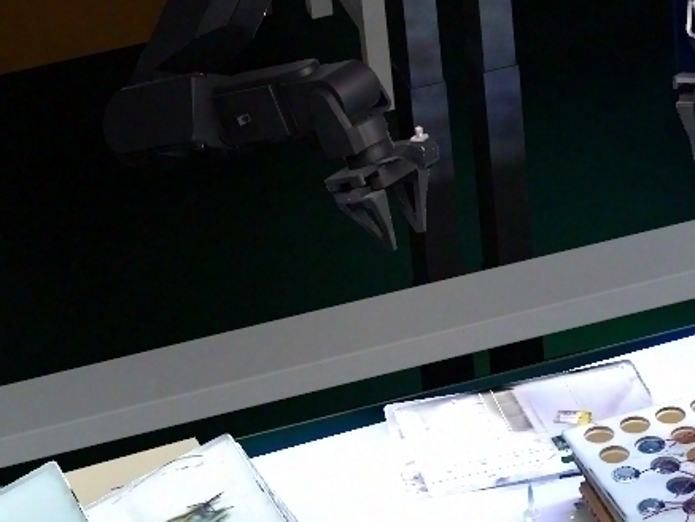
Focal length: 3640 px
Straight-line distance, the surface at (654,484) to the surface at (584,389): 0.34 metres.
The surface at (598,282) lies at a distance from the surface at (368,69) of about 1.29 metres.
The camera's distance to the surface at (621,397) comes out to 4.07 metres.
The surface at (368,69) has a depth from the camera of 4.03 metres.
